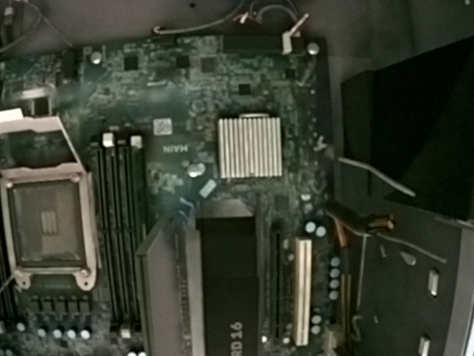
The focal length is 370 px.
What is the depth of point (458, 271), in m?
0.146
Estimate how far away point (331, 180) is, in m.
0.272
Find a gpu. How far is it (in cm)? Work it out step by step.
Location: (229, 308)
Edge pixels: (191, 339), (262, 339)
Apparent size = 262 - 191 = 71 px
True size ≈ 1.1 cm
Depth = focal length * true size / apparent size = 370 * 1.1 / 71 = 5.7 cm
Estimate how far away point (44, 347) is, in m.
0.294
